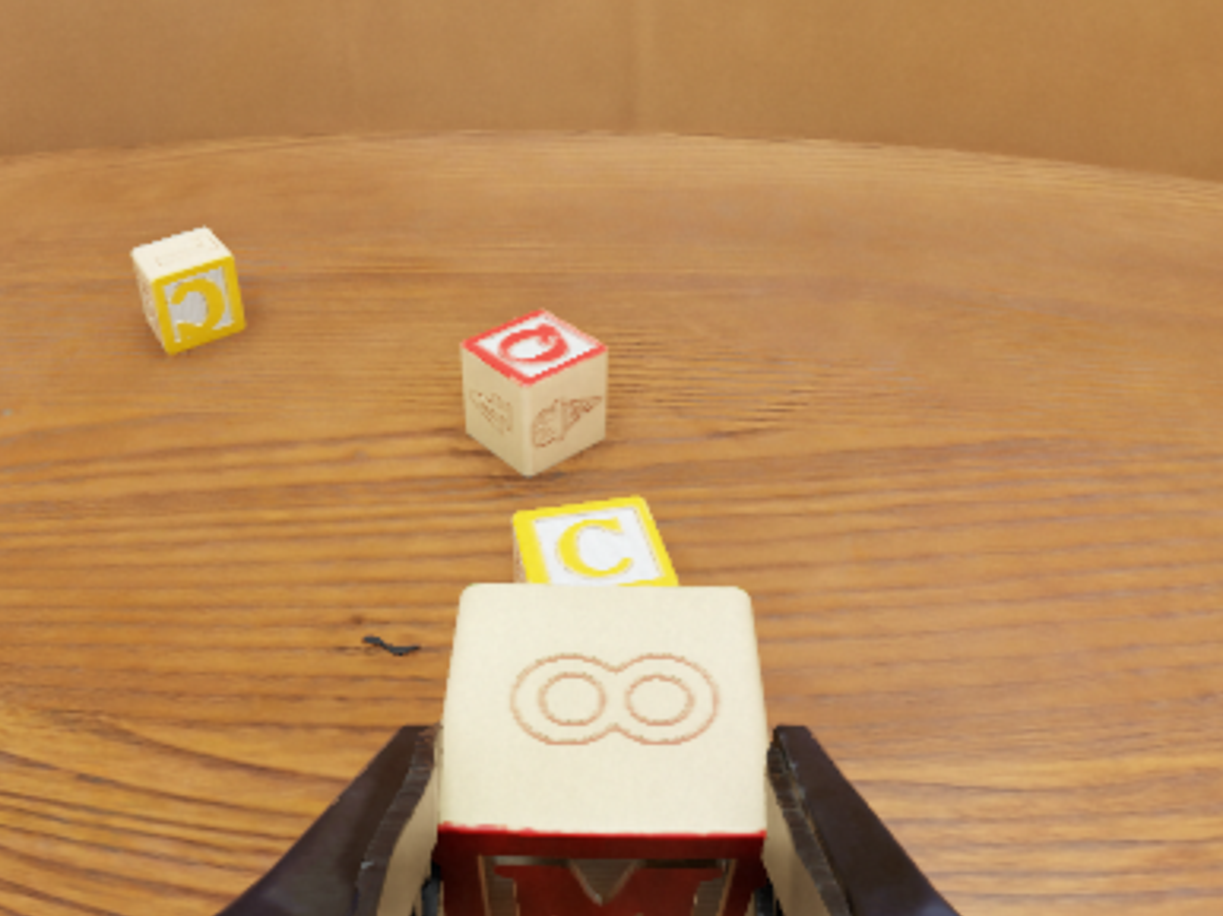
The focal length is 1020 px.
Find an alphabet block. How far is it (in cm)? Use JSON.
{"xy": [559, 803], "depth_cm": 8.2}
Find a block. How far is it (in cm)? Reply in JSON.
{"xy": [175, 293], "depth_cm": 32.0}
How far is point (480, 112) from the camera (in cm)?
50.3
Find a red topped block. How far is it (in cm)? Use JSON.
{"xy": [527, 426], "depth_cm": 26.4}
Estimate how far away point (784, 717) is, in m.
0.208
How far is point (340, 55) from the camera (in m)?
0.490
